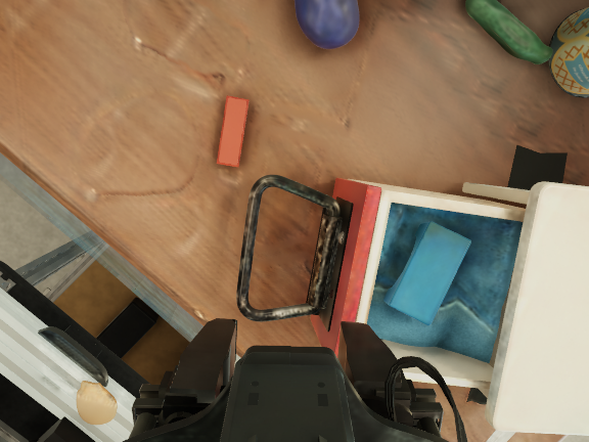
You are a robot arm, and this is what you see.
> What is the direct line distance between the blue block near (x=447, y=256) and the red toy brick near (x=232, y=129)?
About 167 mm.
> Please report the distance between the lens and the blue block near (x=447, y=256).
About 271 mm.
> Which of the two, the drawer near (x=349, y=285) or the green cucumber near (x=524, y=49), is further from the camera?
The green cucumber.
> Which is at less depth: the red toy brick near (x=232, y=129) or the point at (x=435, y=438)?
The point at (x=435, y=438).
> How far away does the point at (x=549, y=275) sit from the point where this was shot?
About 249 mm.
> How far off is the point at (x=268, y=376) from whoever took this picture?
About 108 mm.
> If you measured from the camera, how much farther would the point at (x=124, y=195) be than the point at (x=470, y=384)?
About 42 mm.
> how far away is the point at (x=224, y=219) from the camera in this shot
About 325 mm.
